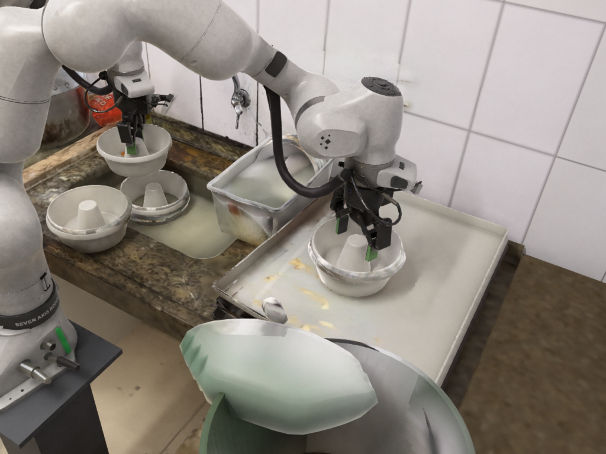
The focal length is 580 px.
**What's the range from the camera to the surface at (72, 414)?**
roughly 3.7 feet

**Which is at a greater distance from the camera, the surface at (10, 3) or the chrome tap at (244, 97)?**
the chrome tap at (244, 97)

**camera to the ring mould at (167, 179) distance pls**
roughly 5.4 feet

**how far away is the surface at (200, 193) from the camera in this shot**
roughly 5.5 feet

**Distance to the surface at (142, 208) exceeds distance to the surface at (305, 285) by how much?**
roughly 1.1 feet

